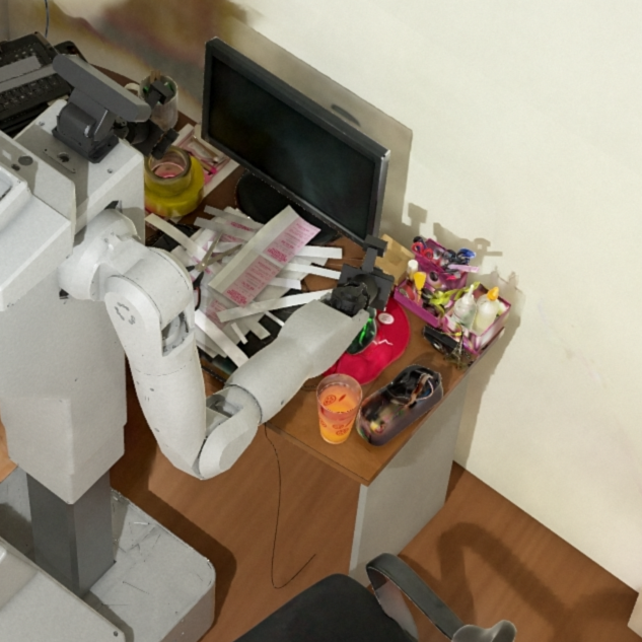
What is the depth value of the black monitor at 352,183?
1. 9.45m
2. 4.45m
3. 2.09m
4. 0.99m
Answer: 2
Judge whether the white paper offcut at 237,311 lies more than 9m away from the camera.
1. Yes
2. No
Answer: 2
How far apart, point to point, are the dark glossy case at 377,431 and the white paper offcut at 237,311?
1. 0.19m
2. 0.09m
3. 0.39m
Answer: 3
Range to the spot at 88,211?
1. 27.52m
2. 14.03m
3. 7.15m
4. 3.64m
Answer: 4
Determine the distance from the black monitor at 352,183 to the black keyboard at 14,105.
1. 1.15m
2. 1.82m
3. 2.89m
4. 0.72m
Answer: 4
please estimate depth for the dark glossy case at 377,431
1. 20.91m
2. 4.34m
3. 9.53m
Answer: 2
